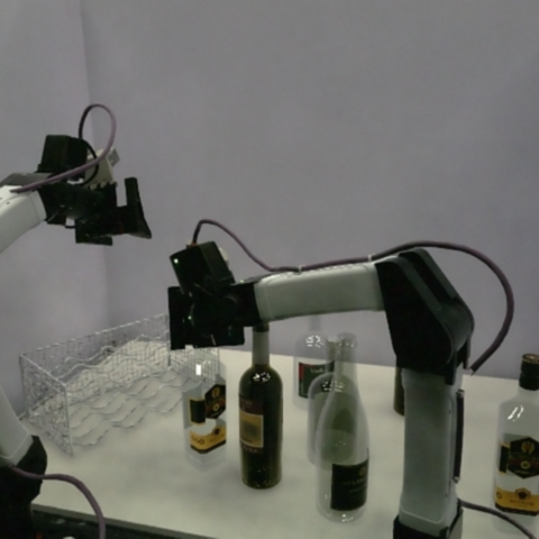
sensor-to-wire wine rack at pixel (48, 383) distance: 1058 mm
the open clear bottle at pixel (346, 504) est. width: 76 mm
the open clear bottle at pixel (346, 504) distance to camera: 851 mm
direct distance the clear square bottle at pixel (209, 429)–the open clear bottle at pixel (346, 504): 270 mm
